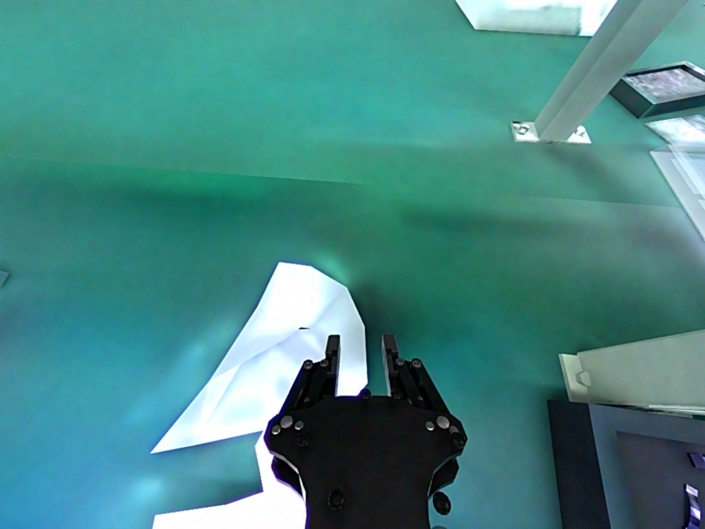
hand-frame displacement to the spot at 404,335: 3.9 cm to the right, 2.0 cm down, 3.0 cm forward
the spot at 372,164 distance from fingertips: 22.5 cm
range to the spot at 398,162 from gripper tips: 23.3 cm
